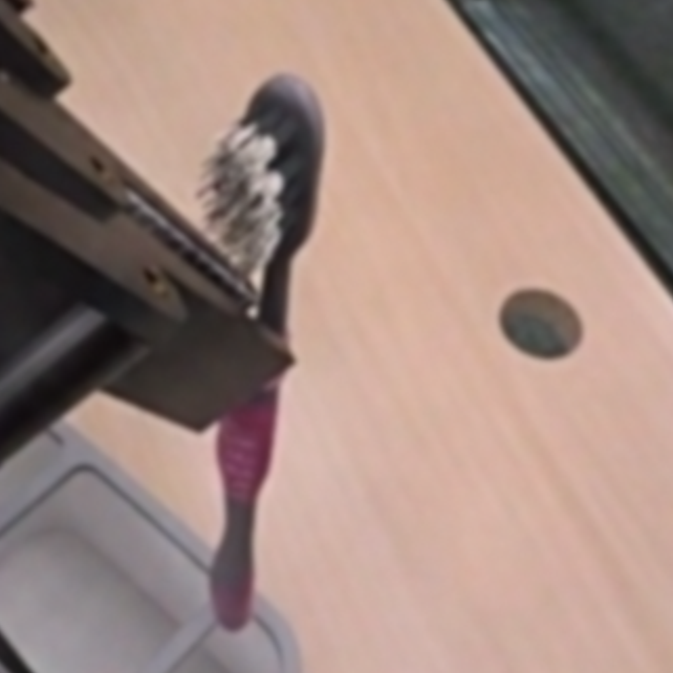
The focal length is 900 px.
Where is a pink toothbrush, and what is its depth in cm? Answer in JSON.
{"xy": [281, 131], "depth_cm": 12.7}
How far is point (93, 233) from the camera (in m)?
0.092
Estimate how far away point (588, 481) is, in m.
0.461
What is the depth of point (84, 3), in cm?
61.4
